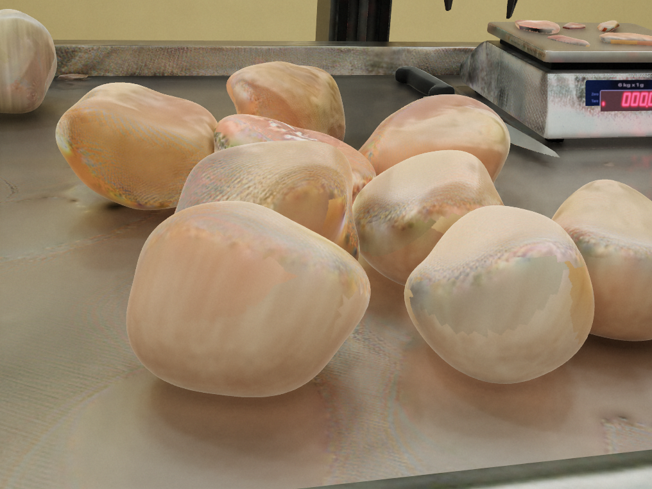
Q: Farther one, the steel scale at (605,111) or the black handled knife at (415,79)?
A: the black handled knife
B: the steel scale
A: A
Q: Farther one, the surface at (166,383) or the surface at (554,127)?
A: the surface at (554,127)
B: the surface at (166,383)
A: A
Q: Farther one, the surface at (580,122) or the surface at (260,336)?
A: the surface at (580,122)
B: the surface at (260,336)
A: A
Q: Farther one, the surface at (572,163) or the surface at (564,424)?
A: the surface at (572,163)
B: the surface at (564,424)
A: A
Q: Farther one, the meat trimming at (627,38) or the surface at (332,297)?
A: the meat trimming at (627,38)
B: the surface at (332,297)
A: A
